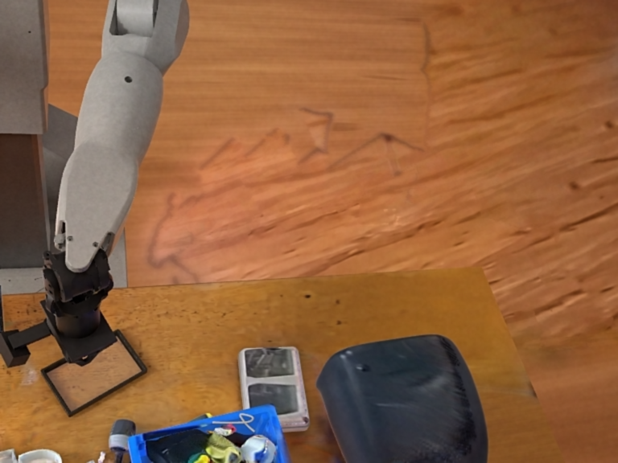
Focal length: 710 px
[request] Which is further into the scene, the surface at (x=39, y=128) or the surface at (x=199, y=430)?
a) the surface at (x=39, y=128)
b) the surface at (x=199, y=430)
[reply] a
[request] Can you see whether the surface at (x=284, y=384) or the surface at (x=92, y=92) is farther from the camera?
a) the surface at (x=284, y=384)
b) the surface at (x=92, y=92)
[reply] a
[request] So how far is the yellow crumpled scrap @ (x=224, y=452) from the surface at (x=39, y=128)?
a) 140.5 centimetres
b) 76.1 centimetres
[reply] b
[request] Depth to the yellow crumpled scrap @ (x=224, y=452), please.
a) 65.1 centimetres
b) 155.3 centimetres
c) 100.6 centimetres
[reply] c
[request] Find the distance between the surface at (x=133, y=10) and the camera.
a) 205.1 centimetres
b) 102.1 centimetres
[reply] b
